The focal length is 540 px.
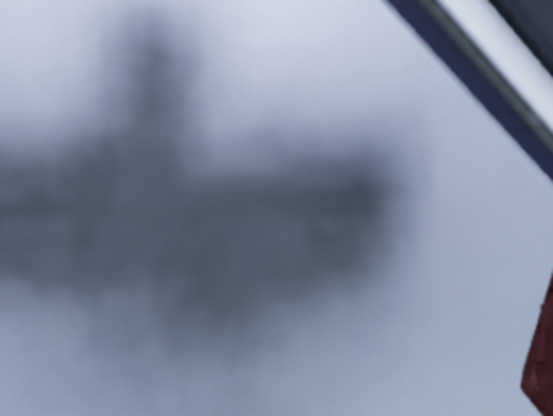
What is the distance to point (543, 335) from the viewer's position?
0.08 metres

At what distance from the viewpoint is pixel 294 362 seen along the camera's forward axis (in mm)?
179

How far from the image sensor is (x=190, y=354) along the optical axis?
171mm

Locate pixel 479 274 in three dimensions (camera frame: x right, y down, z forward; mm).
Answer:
(63, 22, 180)

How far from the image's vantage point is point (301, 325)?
0.573 ft

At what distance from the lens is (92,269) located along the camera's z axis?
157mm

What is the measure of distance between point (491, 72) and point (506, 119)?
0.063 feet

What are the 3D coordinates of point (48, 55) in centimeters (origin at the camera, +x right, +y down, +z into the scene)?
(-5.9, -3.9, 13.8)

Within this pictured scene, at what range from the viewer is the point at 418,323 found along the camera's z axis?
0.18 metres

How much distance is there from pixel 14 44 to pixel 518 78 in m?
0.14

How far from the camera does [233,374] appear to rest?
0.18 meters

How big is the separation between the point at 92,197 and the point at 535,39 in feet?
0.43

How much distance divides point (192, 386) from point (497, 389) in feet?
0.35

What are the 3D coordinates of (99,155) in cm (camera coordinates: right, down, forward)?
(-5.0, -1.4, 14.8)

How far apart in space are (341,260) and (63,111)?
0.301ft

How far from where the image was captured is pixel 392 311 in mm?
179

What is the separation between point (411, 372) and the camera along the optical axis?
0.616ft
